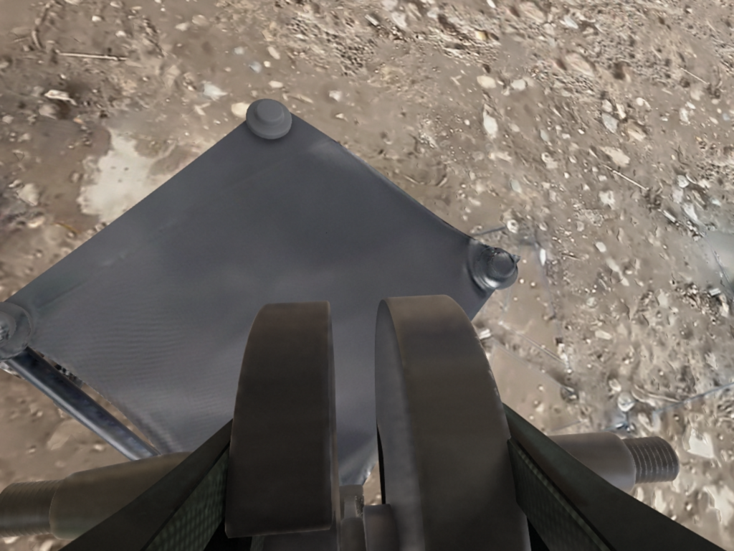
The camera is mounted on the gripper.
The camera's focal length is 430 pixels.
<question>Range to the metal crankshaft at 419,407, in centimeters?</question>
<answer>Looks like 7.9 centimeters.</answer>
<question>Tell me if the spot at 492,484 is beyond 10 centimeters from the camera.</question>
<answer>no</answer>
<question>How far does the spot at 657,450 lie from the point of view of this shot, in centimeters?</question>
<answer>Its depth is about 11.8 centimeters.</answer>
